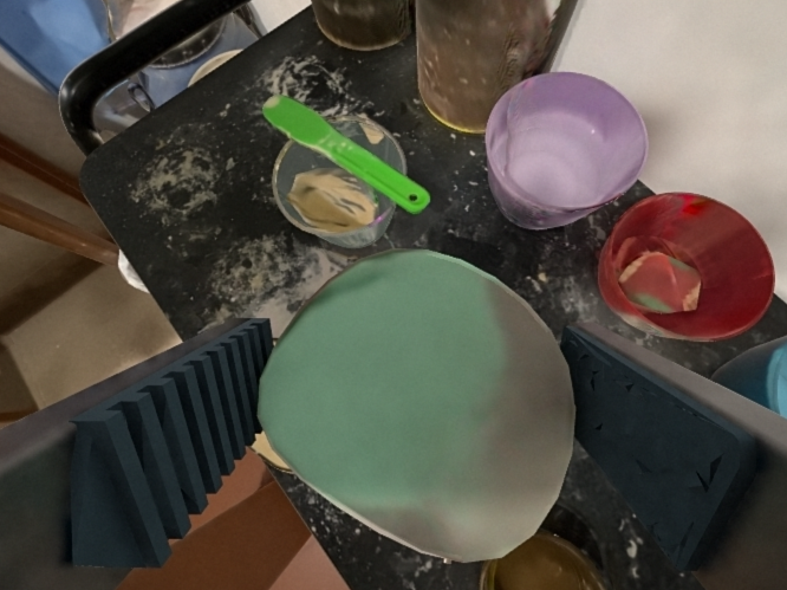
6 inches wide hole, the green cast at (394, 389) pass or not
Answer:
Yes
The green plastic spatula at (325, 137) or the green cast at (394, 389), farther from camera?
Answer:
green plastic spatula
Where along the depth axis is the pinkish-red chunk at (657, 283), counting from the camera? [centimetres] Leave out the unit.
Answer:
21.3
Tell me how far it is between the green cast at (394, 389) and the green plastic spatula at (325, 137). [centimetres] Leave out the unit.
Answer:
22.4
